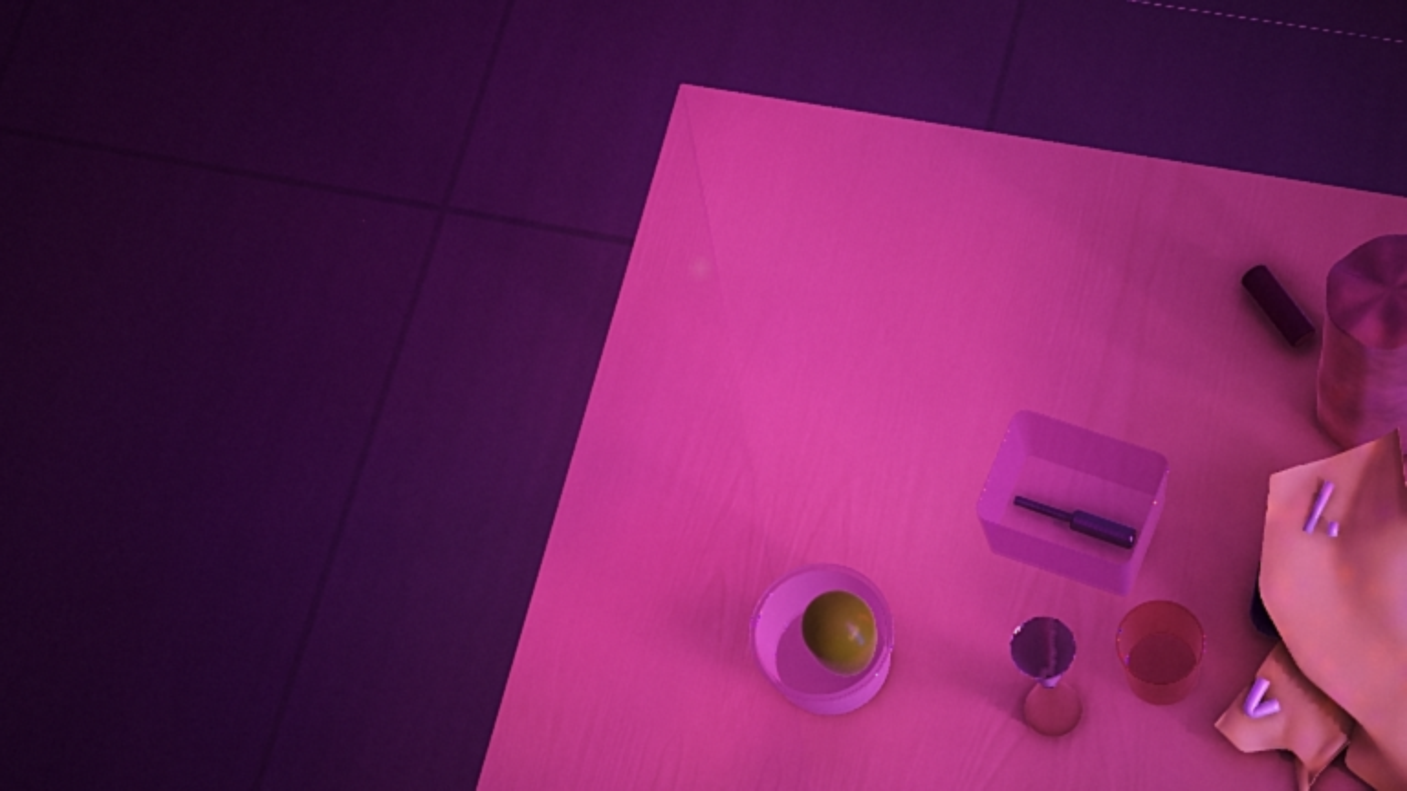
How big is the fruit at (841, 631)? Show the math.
Physical size ≈ 5.7 cm
Edge pixels: (808, 649), (873, 616)
Size in the image = sqrt((873 - 808)^2 + (649 - 616)^2) = 73 px
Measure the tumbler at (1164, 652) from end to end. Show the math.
Physical size ≈ 6.6 cm
Edge pixels: (1117, 652), (1203, 652)
Size in the image = 1203 - 1117 = 86 px
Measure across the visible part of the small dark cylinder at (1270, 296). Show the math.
Physical size ≈ 7.6 cm
Edge pixels: (1249, 269), (1306, 342)
Size in the image = sqrt((1306 - 1249)^2 + (342 - 269)^2) = 93 px
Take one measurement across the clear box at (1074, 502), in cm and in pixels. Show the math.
Physical size ≈ 13.5 cm
Edge pixels: (989, 474), (1153, 529)
Size in the image = sqrt((1153 - 989)^2 + (529 - 474)^2) = 173 px
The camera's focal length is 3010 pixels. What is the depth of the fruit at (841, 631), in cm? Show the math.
Depth = focal length * physical size / size in the image = 3010 * 5.7 / 73 = 235.0 cm
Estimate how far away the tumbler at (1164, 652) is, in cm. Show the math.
Depth = focal length * physical size / size in the image = 3010 * 6.6 / 86 = 231.0 cm
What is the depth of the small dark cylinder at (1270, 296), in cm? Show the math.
Depth = focal length * physical size / size in the image = 3010 * 7.6 / 93 = 246.0 cm
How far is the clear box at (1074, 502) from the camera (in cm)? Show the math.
Depth = focal length * physical size / size in the image = 3010 * 13.5 / 173 = 234.9 cm
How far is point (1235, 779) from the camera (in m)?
2.325
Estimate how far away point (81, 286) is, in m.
3.533
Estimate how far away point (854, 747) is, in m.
2.382
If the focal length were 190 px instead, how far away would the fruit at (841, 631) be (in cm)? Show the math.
Depth = focal length * physical size / size in the image = 190 * 5.7 / 73 = 14.8 cm
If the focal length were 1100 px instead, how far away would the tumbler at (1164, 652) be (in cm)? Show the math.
Depth = focal length * physical size / size in the image = 1100 * 6.6 / 86 = 84.4 cm
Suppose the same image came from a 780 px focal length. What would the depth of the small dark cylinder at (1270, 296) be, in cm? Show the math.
Depth = focal length * physical size / size in the image = 780 * 7.6 / 93 = 63.7 cm
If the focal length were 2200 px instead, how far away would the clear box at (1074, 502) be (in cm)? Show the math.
Depth = focal length * physical size / size in the image = 2200 * 13.5 / 173 = 171.7 cm
